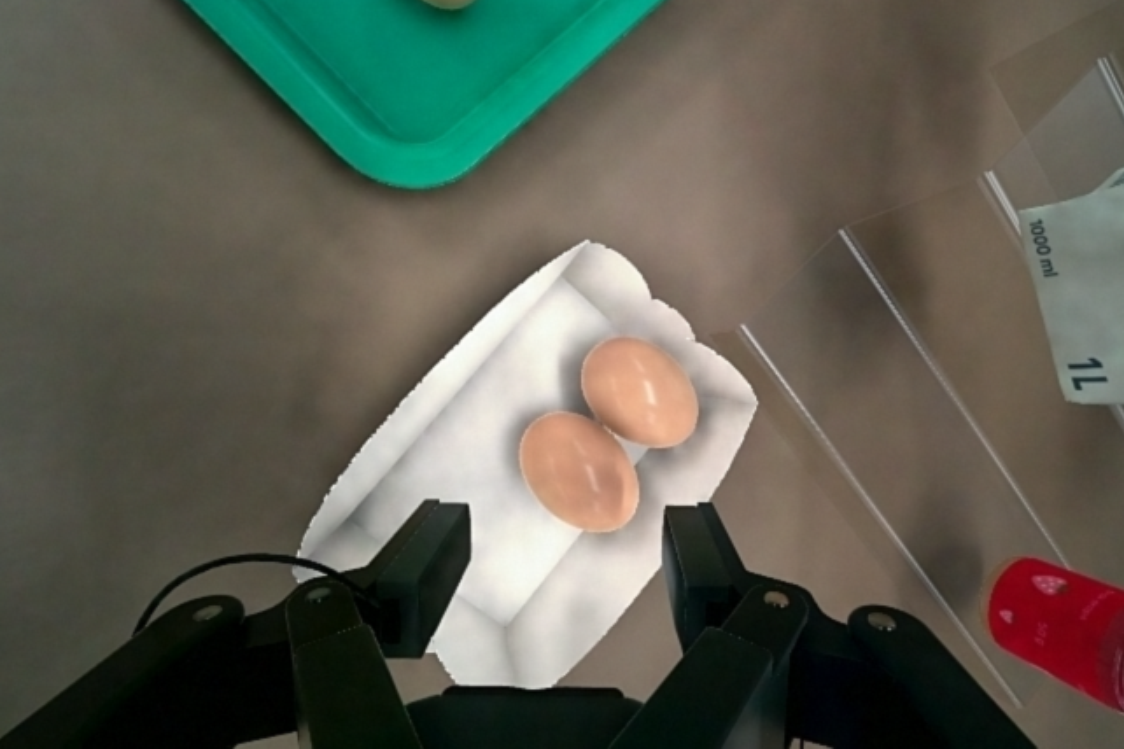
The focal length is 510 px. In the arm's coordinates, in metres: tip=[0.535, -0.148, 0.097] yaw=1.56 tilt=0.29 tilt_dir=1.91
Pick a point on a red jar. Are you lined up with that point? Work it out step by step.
Red jar: pixel (1061, 639)
Going straight down, the gripper lands at: (552, 492)
Gap right in the picture ≈ 0.234 m
Gap up in the picture ≈ -0.075 m
Picture right, in the arm's axes = (cos(yaw), sin(yaw)) = (cos(1.56), sin(1.56)) = (0.011, 1.000)
Picture up, in the arm's axes = (-sin(yaw), cos(yaw)) = (-1.000, 0.011)
Move = gap right * picture right + gap up * picture up = 0.234 * (0.011, 1.000) + (-0.075) * (-1.000, 0.011) = (0.078, 0.233) m
Goal = tip + move = (0.535, -0.148) + (0.078, 0.233) = (0.613, 0.085) m
Distance to move = sqrt(0.078^2 + 0.233^2) = 0.246 m
Lined up (within 0.02 m)? 0.246 >= 0.02, so no
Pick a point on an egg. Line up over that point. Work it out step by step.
Egg: pixel (599, 497)
Going straight down, the gripper lands at: (552, 492)
Gap right in the picture ≈ 0.018 m
Gap up in the picture ≈ -0.002 m
Picture right, in the arm's axes = (cos(yaw), sin(yaw)) = (cos(1.56), sin(1.56)) = (0.011, 1.000)
Picture up, in the arm's axes = (-sin(yaw), cos(yaw)) = (-1.000, 0.011)
Move = gap right * picture right + gap up * picture up = 0.018 * (0.011, 1.000) + (-0.002) * (-1.000, 0.011) = (0.002, 0.018) m
Goal = tip + move = (0.535, -0.148) + (0.002, 0.018) = (0.537, -0.130) m
Distance to move = sqrt(0.002^2 + 0.018^2) = 0.018 m
Already lined up (within 0.02 m)? 0.018 < 0.02, so yes
